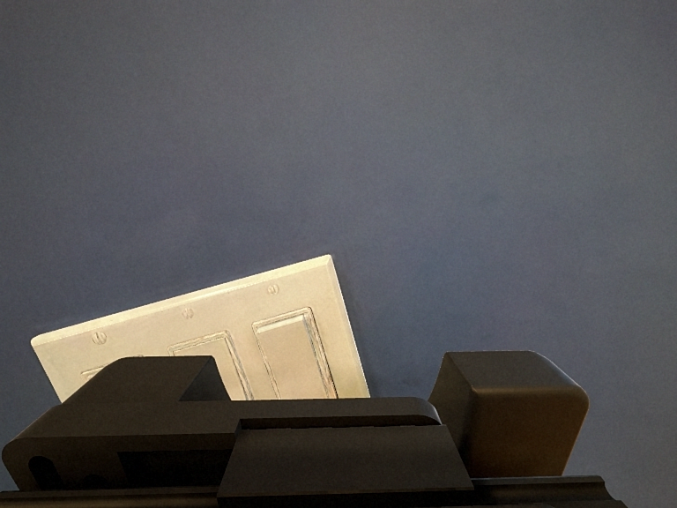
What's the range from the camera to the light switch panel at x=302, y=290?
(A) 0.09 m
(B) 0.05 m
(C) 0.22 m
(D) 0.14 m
(D) 0.14 m

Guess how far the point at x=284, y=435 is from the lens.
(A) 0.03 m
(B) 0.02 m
(A) 0.03 m

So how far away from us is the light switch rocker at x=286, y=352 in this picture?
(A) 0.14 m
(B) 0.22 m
(A) 0.14 m

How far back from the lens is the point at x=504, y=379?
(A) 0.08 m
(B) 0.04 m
(B) 0.04 m

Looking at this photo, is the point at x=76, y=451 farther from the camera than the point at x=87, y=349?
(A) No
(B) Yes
(A) No

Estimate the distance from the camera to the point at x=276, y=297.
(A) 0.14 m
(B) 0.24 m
(A) 0.14 m

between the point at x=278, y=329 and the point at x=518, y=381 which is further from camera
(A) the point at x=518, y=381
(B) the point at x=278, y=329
(B) the point at x=278, y=329

